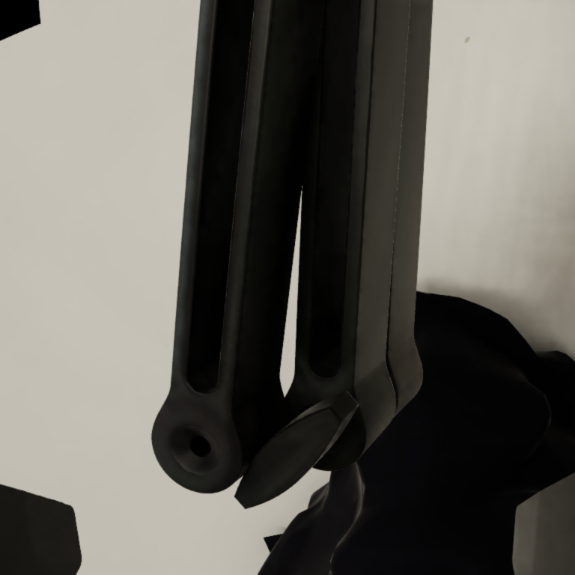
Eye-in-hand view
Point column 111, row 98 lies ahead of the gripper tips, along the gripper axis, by 37.0cm.
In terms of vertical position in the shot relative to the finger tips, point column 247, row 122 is further up.
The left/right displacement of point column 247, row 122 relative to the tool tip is 1.4cm left.
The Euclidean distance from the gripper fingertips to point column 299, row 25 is 10.6cm.
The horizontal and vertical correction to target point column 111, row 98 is 15.3cm left and 4.0cm up.
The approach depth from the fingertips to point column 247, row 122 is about 5.7cm.
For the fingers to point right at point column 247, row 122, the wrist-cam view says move up.
